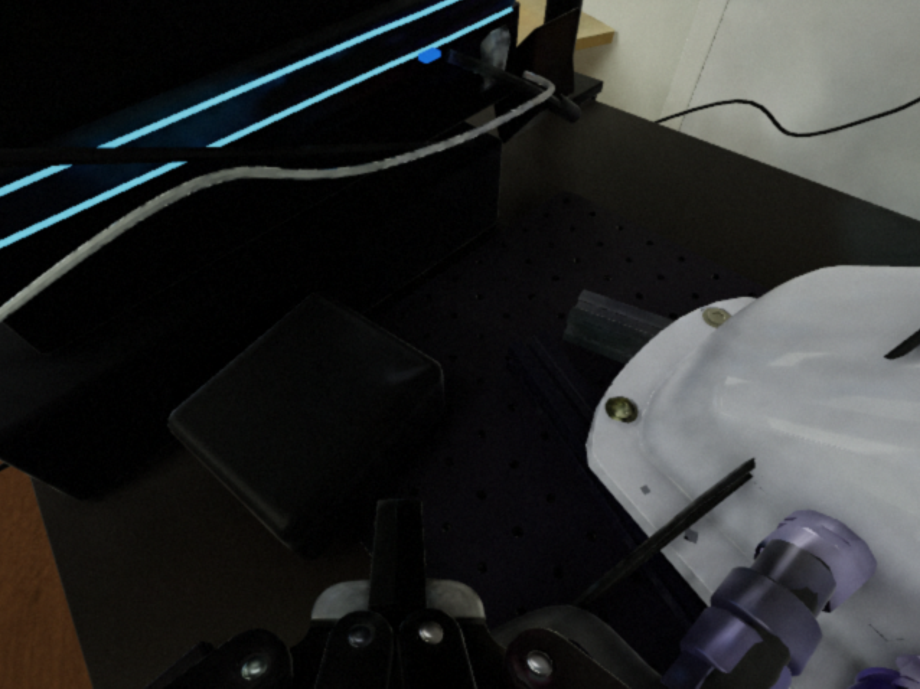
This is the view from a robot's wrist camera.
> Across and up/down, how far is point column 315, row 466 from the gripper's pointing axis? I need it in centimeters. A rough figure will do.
4cm left and 3cm down
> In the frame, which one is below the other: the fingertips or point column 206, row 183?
the fingertips
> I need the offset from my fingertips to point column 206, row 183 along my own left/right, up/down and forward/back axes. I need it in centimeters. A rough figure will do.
8cm left, 9cm up and 9cm forward
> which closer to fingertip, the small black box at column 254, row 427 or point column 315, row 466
point column 315, row 466
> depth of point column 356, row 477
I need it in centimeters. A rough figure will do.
23cm
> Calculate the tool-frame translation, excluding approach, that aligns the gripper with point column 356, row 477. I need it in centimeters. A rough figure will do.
2cm left and 4cm down
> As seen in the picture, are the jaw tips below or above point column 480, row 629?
above
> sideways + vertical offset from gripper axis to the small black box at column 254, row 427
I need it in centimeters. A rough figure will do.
7cm left and 2cm down
